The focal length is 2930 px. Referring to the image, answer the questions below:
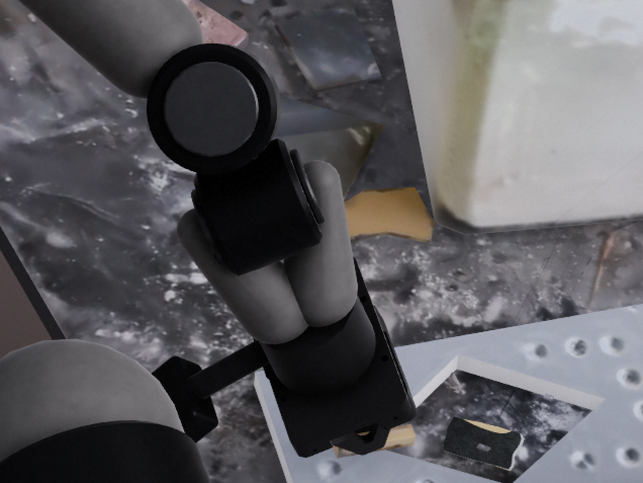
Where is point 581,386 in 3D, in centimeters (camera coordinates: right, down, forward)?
(15.1, 8.4, 169.9)

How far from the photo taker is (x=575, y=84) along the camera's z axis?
66.54 inches

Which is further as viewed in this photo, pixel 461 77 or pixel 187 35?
pixel 461 77

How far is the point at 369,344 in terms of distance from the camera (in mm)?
1530

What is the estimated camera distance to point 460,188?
1.75 metres

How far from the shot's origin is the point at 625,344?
5.649 feet

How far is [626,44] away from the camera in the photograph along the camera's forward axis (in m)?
1.67

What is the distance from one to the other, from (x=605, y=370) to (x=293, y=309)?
0.939ft

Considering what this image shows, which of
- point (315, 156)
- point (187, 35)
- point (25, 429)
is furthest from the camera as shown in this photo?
point (315, 156)

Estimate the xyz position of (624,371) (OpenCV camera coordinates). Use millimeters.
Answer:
(176, 75, 1709)

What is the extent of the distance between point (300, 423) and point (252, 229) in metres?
0.12

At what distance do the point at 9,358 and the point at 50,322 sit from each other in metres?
0.73

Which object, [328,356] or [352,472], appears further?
[352,472]

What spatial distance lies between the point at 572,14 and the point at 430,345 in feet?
0.70

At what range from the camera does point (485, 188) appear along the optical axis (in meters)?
1.74

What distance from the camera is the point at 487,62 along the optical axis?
5.466 feet

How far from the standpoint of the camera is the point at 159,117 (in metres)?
1.43
